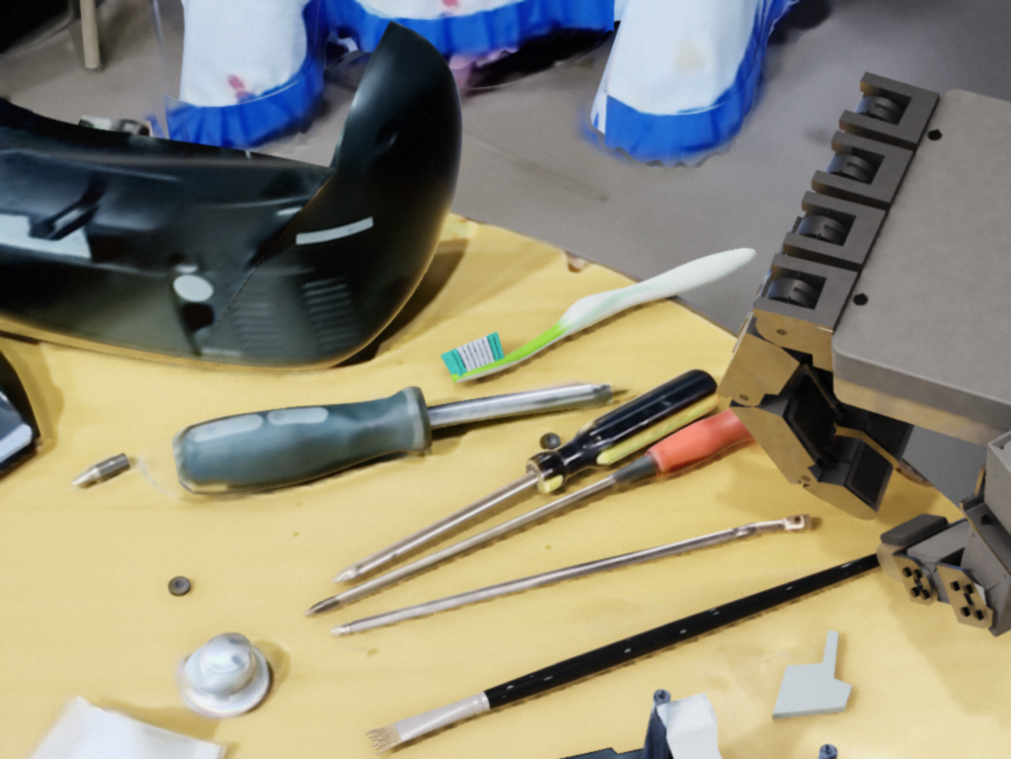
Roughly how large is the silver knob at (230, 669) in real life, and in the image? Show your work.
True size ≈ 3.4 cm
Edges: (193, 707), (255, 645)
Size in pixels = √((255 − 193)² + (707 − 645)²) = 88 px
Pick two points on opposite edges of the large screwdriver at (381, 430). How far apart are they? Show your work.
True size ≈ 20.2 cm
Edges: (175, 463), (636, 390)
Size in pixels = √((636 − 175)² + (463 − 390)²) = 467 px
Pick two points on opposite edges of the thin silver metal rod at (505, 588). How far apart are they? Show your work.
True size ≈ 20.1 cm
Edges: (329, 628), (810, 519)
Size in pixels = √((810 − 329)² + (628 − 519)²) = 493 px
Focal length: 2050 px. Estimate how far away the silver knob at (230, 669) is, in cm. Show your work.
Depth = focal length × true size ÷ size in pixels = 2050 × 3.4 ÷ 88 = 79.2 cm
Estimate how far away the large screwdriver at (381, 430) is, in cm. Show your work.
Depth = focal length × true size ÷ size in pixels = 2050 × 20.2 ÷ 467 = 88.7 cm
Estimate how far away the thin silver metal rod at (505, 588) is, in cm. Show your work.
Depth = focal length × true size ÷ size in pixels = 2050 × 20.1 ÷ 493 = 83.6 cm
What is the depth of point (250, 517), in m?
0.85
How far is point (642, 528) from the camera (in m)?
0.85
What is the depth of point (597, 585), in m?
0.82
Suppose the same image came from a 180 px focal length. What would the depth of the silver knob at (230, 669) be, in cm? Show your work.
Depth = focal length × true size ÷ size in pixels = 180 × 3.4 ÷ 88 = 7.0 cm
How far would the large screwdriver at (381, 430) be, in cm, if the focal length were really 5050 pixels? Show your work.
Depth = focal length × true size ÷ size in pixels = 5050 × 20.2 ÷ 467 = 218.4 cm
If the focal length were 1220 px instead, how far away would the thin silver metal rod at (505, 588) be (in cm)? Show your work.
Depth = focal length × true size ÷ size in pixels = 1220 × 20.1 ÷ 493 = 49.7 cm
